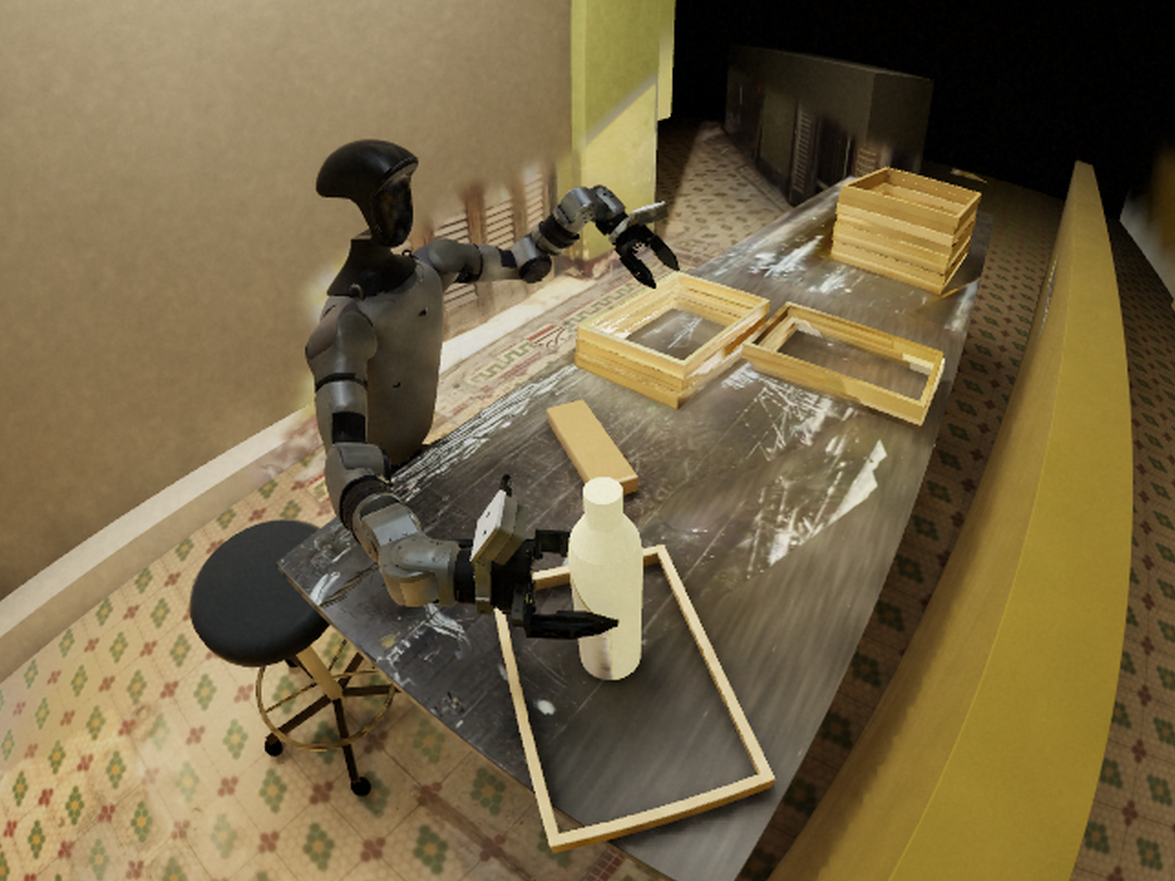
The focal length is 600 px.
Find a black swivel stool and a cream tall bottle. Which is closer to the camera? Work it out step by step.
Black swivel stool: at (236, 578), depth ≈ 91.5 cm
Cream tall bottle: at (605, 569), depth ≈ 46.8 cm
Compare the depths: 46.8 < 91.5
Closer to the camera: cream tall bottle
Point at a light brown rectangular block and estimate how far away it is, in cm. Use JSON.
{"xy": [576, 435], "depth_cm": 85.4}
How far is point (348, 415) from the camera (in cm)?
63.4
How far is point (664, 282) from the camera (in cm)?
118.4
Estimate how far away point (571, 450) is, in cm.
83.0
